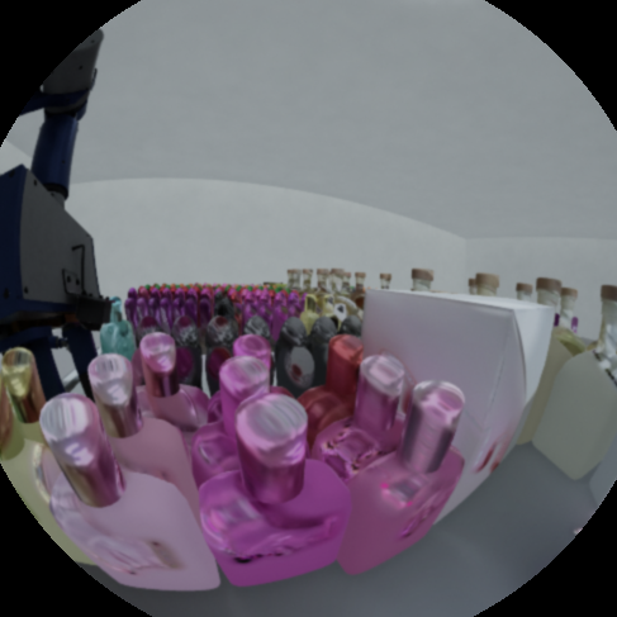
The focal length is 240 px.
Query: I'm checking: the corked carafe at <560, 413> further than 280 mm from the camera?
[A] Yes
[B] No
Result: [B]
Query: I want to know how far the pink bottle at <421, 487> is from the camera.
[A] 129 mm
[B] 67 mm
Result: [B]
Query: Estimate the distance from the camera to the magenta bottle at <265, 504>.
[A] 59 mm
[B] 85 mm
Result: [A]
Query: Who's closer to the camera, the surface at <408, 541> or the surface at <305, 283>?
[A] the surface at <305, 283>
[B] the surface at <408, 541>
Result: [B]
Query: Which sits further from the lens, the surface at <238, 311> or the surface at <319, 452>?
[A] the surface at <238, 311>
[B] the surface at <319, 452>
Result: [A]
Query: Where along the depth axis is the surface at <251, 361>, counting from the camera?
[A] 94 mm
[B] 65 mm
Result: [A]
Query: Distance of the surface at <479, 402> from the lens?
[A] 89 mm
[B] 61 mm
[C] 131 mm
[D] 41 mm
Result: [A]
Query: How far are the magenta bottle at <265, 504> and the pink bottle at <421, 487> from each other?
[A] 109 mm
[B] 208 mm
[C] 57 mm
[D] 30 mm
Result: [C]
